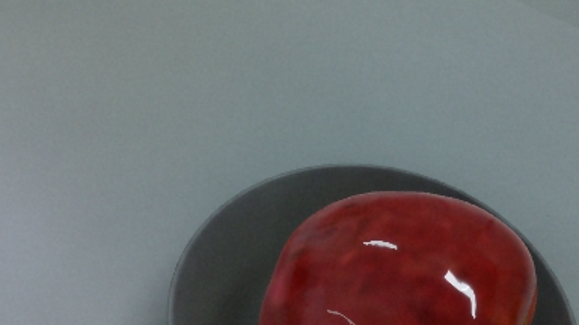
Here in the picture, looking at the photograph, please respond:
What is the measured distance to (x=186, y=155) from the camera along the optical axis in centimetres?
28.0

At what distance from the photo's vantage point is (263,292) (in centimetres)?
21.6

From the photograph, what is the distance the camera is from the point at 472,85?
0.348m

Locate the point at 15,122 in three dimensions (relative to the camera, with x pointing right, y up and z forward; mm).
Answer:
(-128, 18, 287)

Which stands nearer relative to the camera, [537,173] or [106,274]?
[106,274]

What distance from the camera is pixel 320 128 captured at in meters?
0.304

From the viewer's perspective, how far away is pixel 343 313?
13.4 centimetres

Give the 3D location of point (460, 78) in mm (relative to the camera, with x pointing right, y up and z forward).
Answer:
(104, 51, 352)

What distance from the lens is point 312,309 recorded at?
0.455 ft

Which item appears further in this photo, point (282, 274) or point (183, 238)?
point (183, 238)

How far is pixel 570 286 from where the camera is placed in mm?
238

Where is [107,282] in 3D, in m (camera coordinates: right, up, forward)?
(-0.068, -0.045, 0.223)

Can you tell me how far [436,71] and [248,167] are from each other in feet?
0.481

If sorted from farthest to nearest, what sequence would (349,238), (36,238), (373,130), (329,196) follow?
(373,130)
(36,238)
(329,196)
(349,238)

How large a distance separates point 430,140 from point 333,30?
11.5 centimetres

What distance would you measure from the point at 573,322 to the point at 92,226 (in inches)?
7.18

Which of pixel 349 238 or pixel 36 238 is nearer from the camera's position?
pixel 349 238

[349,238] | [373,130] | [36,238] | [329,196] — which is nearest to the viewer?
[349,238]

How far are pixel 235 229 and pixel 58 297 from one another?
0.073 meters

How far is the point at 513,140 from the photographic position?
12.22 inches

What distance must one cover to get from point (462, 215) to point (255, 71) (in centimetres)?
21.3

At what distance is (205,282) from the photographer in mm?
188

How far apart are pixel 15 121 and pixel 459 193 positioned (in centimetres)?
20.9
